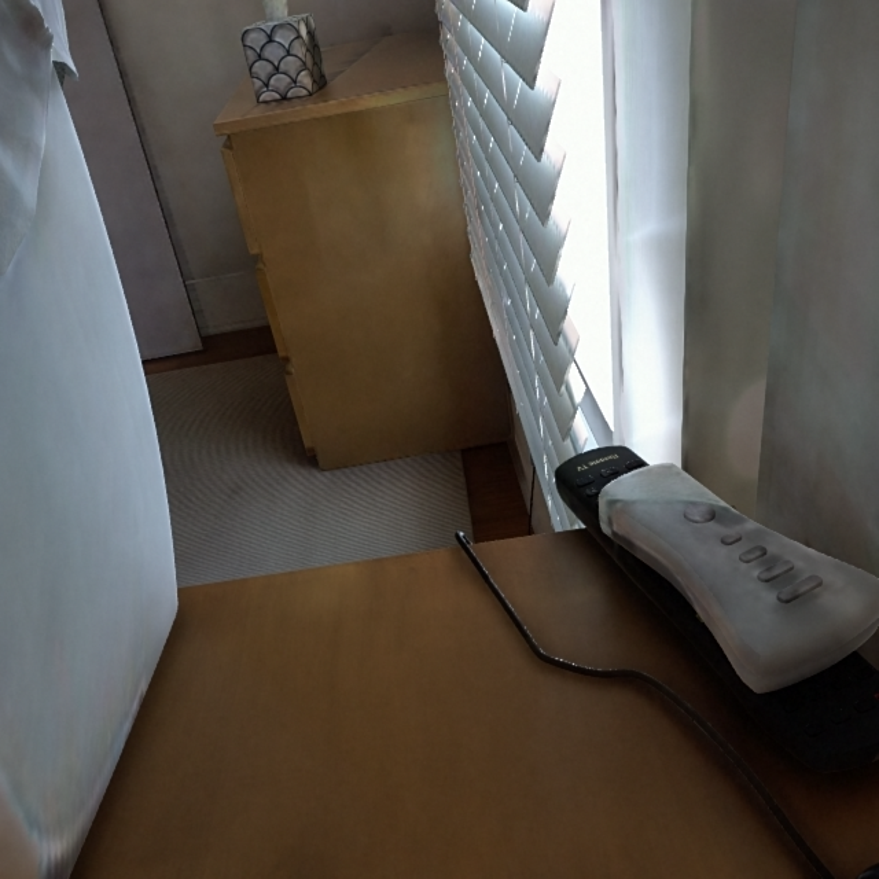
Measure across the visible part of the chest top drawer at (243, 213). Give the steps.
Actual span ≈ 20.8 cm
Edge pixels: (223, 143), (255, 255)
Span in pixels = √((255 − 223)² + (255 − 143)²) = 116 px
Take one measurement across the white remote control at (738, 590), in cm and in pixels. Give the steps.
Actual span ≈ 12.3 cm
Edge pixels: (599, 513), (850, 653)
Span in pixels = √((850 − 599)² + (653 − 513)²) = 287 px
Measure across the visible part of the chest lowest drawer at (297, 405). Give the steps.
Actual span ≈ 20.7 cm
Edge pixels: (286, 365), (311, 454)
Span in pixels = √((311 − 286)² + (454 − 365)²) = 92 px
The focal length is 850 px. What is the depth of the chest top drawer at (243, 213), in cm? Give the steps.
Depth = focal length × actual span ÷ span in pixels = 850 × 20.8 ÷ 116 = 152.4 cm
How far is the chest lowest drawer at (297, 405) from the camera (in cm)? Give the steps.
Depth = focal length × actual span ÷ span in pixels = 850 × 20.7 ÷ 92 = 191.2 cm
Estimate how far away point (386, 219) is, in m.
1.615
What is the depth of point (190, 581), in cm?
164.5
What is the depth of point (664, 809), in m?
0.320
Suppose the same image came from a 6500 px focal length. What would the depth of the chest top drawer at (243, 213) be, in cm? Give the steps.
Depth = focal length × actual span ÷ span in pixels = 6500 × 20.8 ÷ 116 = 1165.5 cm
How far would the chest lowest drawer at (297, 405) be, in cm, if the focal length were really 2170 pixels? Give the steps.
Depth = focal length × actual span ÷ span in pixels = 2170 × 20.7 ÷ 92 = 488.2 cm
